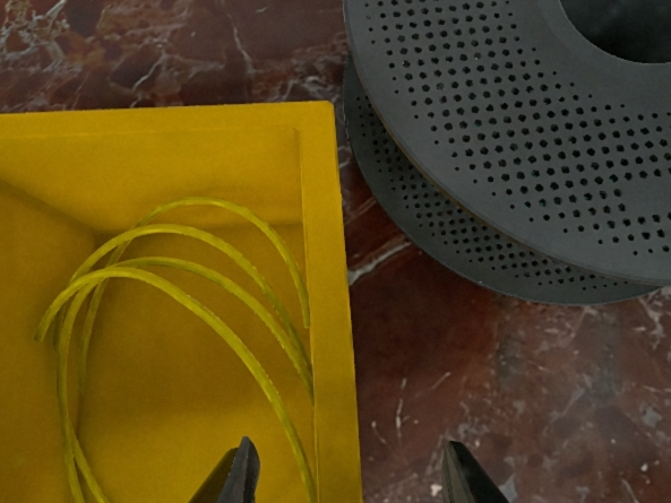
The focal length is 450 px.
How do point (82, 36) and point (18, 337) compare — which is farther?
point (82, 36)

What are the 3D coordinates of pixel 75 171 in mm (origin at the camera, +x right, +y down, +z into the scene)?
(-81, -25, 144)

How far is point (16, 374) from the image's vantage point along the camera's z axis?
0.153m

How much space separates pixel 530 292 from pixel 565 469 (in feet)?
0.232

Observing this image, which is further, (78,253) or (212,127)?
(78,253)

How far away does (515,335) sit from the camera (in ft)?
0.615

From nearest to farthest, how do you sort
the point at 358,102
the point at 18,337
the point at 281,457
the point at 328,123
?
the point at 328,123, the point at 18,337, the point at 281,457, the point at 358,102

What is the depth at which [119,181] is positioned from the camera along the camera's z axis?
0.499 feet

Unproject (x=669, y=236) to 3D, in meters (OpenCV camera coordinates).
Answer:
(0.097, -0.004, 0.126)

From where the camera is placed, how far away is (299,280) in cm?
13.1

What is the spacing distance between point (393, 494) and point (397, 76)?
0.154m

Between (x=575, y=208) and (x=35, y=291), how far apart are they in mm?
180

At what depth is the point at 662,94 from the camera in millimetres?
135

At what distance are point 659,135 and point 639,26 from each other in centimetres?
8.0

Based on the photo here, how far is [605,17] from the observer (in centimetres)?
18.8

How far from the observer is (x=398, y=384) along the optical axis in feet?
0.605

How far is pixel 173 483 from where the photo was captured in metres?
0.176
